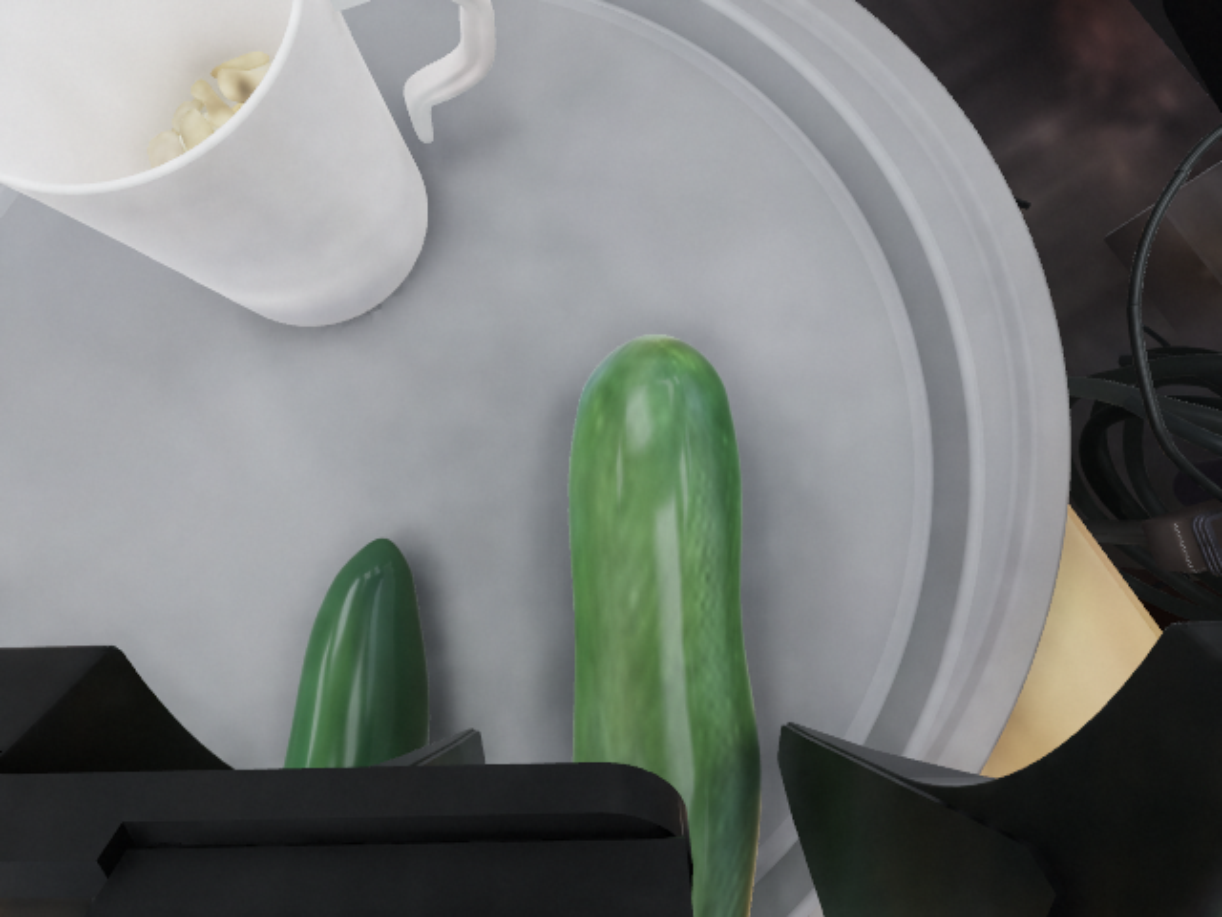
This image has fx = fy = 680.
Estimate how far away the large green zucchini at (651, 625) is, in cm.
15.0
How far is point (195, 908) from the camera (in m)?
0.032
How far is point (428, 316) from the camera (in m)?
0.193
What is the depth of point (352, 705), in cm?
15.6
